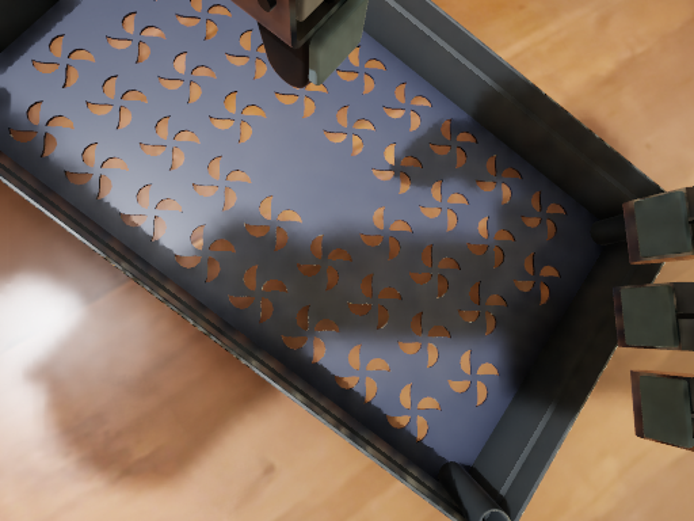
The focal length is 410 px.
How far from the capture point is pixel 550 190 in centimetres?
25.7

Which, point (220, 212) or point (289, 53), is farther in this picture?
point (220, 212)

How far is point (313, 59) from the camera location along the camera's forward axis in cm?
10.6

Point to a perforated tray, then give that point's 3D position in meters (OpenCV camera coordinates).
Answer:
(487, 478), at (0.072, 0.112, 0.211)

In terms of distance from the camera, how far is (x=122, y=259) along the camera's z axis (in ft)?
0.605

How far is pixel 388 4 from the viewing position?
0.225 meters

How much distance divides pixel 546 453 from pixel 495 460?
0.032 m

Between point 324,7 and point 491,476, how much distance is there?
0.718ft

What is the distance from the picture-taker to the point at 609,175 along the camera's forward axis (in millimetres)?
229

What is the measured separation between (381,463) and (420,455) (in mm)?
57

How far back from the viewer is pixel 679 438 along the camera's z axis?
0.139 meters

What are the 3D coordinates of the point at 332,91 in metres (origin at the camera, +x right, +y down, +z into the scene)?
(-0.009, -0.101, 0.244)

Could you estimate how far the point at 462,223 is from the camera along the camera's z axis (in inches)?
9.66

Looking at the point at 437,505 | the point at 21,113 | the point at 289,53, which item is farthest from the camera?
the point at 21,113

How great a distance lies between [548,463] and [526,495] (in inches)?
0.69

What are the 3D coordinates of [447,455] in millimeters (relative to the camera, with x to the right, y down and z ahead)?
(56, 107, 226)

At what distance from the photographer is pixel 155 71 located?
9.05 inches

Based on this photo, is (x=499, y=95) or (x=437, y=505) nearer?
(x=437, y=505)
